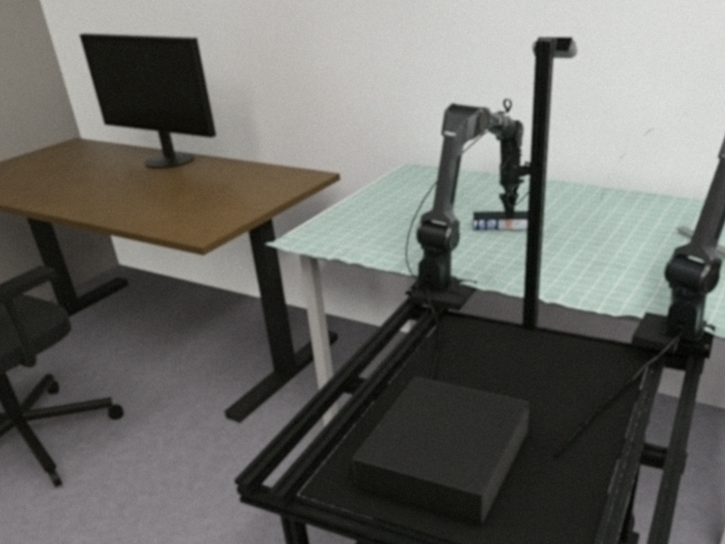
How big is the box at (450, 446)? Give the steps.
Actual size ~ 24.3 cm
Edges: (377, 425), (511, 465)
Apparent size = sqrt((511 - 377)**2 + (465 - 425)**2) = 140 px
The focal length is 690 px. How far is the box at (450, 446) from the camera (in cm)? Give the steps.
Distance = focal length * actual size / apparent size = 690 * 24.3 / 140 = 119.8 cm
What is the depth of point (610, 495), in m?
1.117
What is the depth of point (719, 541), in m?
1.965
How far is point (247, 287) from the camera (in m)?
3.383
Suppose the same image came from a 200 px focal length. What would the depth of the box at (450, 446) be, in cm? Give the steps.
Distance = focal length * actual size / apparent size = 200 * 24.3 / 140 = 34.7 cm
